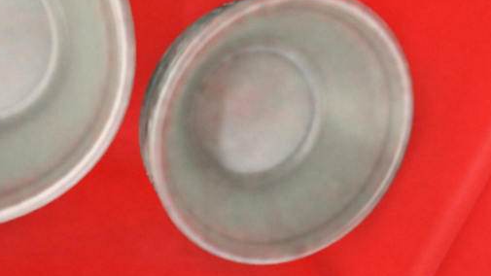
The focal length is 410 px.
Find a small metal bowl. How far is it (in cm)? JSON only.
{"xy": [270, 144], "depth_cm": 27.0}
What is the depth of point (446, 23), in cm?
23.2
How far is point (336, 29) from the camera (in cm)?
21.6
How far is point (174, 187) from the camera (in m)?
0.212
